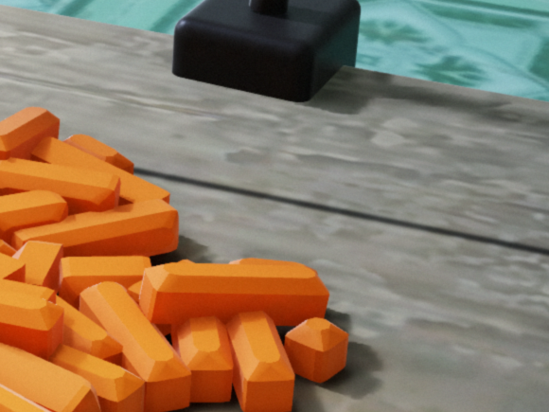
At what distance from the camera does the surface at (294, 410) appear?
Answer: About 290 mm
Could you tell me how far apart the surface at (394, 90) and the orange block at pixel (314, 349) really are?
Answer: About 117 mm
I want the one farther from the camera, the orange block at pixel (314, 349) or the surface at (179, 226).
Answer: The surface at (179, 226)
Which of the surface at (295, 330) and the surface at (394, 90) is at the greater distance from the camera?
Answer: The surface at (394, 90)
